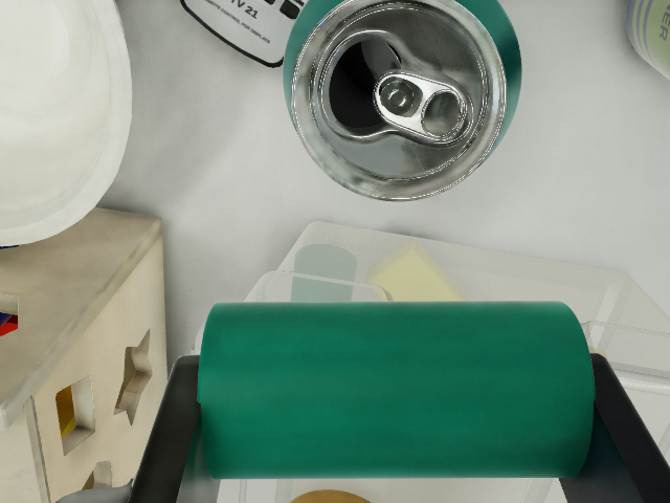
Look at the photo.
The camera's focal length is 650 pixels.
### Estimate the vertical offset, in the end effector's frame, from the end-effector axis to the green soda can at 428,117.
27 mm up

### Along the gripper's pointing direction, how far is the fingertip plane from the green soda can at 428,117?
69 mm

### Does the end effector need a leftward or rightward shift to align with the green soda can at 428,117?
Right

